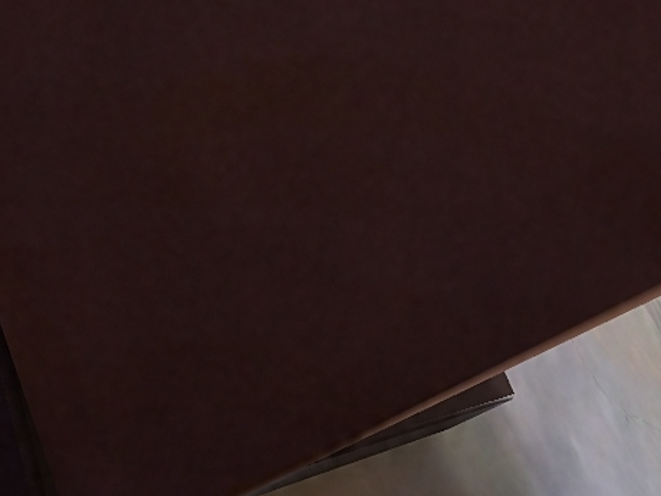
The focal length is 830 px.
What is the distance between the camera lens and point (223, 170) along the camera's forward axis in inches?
6.53

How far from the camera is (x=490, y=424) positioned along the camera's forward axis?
501 mm

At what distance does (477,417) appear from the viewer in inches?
19.34

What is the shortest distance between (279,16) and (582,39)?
0.060m

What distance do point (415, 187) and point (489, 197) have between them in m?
0.014

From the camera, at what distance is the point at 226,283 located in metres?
0.166

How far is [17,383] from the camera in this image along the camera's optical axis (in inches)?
7.60

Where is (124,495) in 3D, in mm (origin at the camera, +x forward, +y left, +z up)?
(177, 41, -49)

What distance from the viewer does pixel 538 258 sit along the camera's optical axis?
13.6cm

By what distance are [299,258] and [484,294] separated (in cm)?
3.7

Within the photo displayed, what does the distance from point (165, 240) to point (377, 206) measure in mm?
47

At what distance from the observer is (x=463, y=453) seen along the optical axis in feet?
1.491

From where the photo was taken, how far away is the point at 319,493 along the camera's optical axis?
1.108 ft

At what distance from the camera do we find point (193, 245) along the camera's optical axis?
169 millimetres

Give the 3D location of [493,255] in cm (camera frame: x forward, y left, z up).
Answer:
(13.9, -2.8, -0.1)

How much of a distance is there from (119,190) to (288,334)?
49 millimetres

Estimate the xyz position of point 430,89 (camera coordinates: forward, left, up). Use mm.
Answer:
(145, -18, 28)
